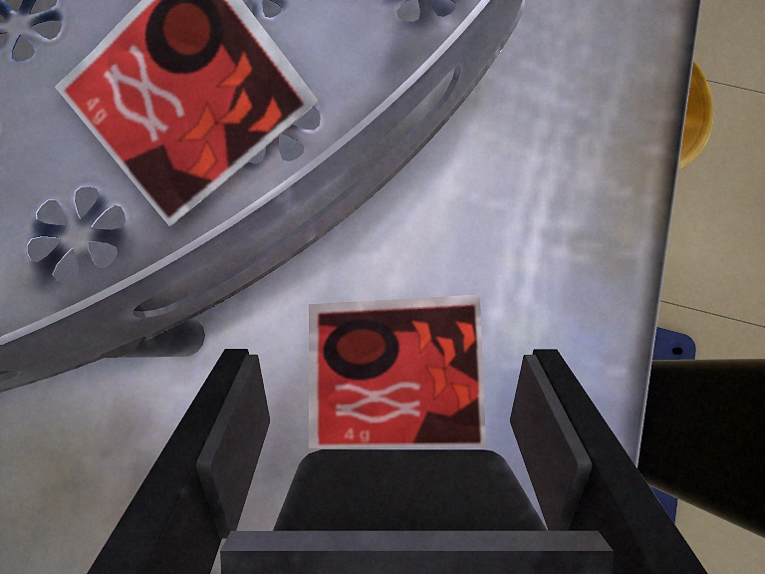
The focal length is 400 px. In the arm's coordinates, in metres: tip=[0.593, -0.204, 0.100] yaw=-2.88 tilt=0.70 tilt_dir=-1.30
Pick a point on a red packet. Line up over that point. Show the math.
Red packet: pixel (377, 346)
Spot straight below the gripper: (389, 385)
Offset right in the picture ≈ -0.005 m
Offset up in the picture ≈ 0.013 m
Picture right, in the arm's axes = (cos(yaw), sin(yaw)) = (cos(-2.88), sin(-2.88)) = (-0.966, -0.259)
Picture up, in the arm's axes = (-sin(yaw), cos(yaw)) = (0.259, -0.966)
Move = offset right * picture right + offset up * picture up = -0.005 * (-0.966, -0.259) + 0.013 * (0.259, -0.966) = (0.008, -0.011) m
New position = tip + move = (0.593, -0.204) + (0.008, -0.011) = (0.601, -0.215) m
Length of the move = sqrt(0.008^2 + (-0.011)^2) = 0.014 m
Lined up before the move (within 0.02 m)? 0.014 < 0.02, so yes
